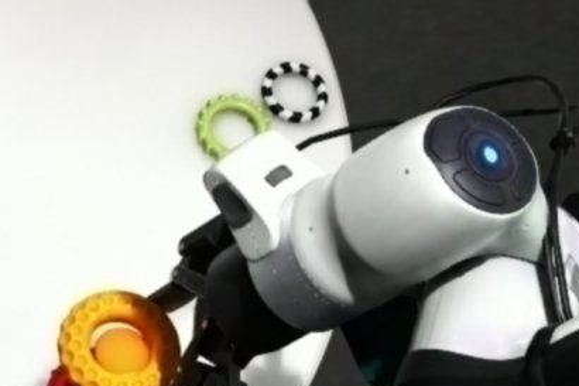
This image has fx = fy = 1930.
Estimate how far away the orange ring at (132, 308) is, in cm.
140.7
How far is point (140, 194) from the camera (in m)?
1.633
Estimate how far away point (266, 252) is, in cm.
118.1
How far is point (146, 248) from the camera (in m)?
1.614
